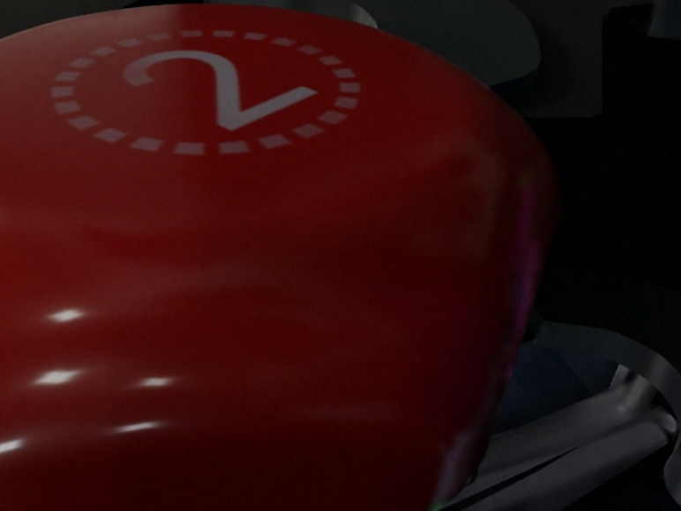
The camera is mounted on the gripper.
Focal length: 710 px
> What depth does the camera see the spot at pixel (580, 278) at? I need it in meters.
0.211
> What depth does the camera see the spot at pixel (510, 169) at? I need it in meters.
0.045
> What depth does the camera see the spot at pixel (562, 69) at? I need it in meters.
0.116
